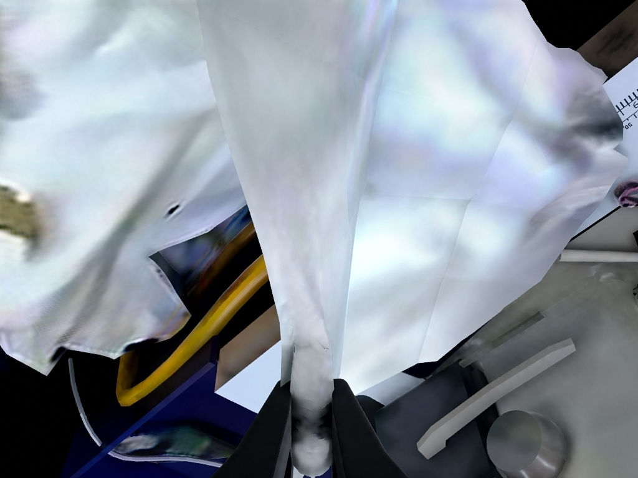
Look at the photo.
Moving forward 40 cm along where it's aimed, does the hand stay short of the sewing machine dial?
A) No
B) Yes
A

Relative to my fingertips, how far to the side is the sewing machine lever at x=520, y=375?
A) right 16.2 cm
B) left 16.2 cm
A

How far would the fingers have to move in a straight line to touch the white rod?
A) 40.7 cm
B) 144.4 cm
C) 76.7 cm
D) 272.0 cm
A

My fingers vs the sewing machine dial: how far apart, left to right?
A) left 15.6 cm
B) right 15.6 cm
B

Please report the distance between the lens and the sewing machine lever.
A) 131.8 cm
B) 64.1 cm
C) 91.9 cm
D) 44.7 cm
D

As the gripper's camera sees it, which way, up or down, to aim at the sewing machine dial?
A) down
B) up
A

